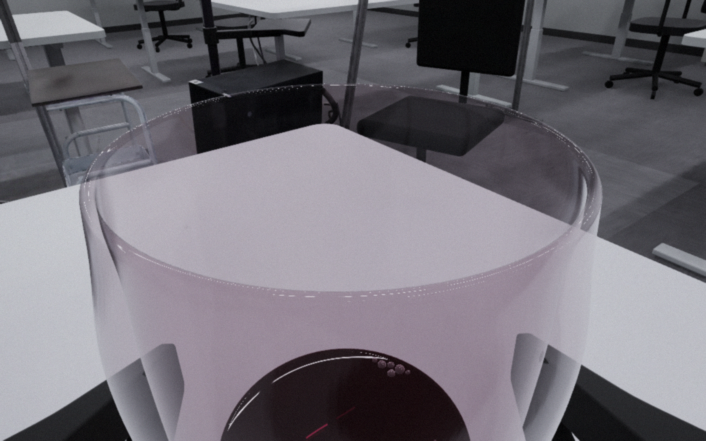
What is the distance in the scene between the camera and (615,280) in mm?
410

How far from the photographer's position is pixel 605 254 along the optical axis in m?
0.444

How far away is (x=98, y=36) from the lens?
1.717m

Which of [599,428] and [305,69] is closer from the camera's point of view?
[599,428]

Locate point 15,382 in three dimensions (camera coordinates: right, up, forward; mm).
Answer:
(-228, -109, 328)

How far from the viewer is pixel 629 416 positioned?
0.072 meters

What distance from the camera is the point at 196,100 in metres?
1.757

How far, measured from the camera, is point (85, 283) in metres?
0.423

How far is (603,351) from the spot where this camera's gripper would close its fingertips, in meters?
0.293

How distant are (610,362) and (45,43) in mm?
1907

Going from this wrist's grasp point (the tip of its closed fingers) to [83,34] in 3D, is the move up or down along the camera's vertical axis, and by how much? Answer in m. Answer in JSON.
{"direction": "up", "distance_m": 0.680}

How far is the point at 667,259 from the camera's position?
1747mm

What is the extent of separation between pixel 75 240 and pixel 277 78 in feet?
4.799

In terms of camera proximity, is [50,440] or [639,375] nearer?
[50,440]

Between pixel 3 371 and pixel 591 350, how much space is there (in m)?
0.411

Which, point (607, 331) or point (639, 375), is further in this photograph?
point (607, 331)

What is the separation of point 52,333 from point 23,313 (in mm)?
42

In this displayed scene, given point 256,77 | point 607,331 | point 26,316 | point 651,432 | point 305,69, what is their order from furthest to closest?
point 305,69
point 256,77
point 26,316
point 607,331
point 651,432

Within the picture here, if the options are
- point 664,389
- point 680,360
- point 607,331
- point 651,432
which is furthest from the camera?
point 607,331

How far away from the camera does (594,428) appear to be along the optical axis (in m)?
0.078

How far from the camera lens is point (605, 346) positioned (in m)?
0.344

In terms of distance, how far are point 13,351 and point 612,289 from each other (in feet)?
1.524

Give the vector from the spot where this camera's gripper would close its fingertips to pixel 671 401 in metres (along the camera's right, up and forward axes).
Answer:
(0.200, -0.080, 0.189)

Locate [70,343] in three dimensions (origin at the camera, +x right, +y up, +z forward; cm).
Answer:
(-20.8, -9.1, 35.9)

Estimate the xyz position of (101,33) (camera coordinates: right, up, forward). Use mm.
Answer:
(-892, 662, 1719)

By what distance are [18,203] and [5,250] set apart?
0.110m

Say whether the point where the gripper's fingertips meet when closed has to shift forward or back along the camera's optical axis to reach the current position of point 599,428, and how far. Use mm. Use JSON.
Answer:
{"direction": "back", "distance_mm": 38}
